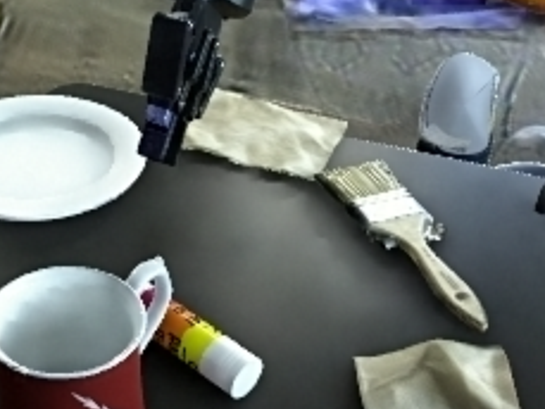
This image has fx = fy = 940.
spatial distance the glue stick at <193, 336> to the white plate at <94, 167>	25 centimeters
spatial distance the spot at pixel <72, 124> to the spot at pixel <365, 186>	28 centimeters
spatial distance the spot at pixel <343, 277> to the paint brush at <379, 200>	9 centimeters
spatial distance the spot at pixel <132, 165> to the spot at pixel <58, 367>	25 centimeters
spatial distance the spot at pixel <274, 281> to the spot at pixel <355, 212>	10 centimeters
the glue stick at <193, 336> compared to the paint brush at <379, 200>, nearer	The glue stick
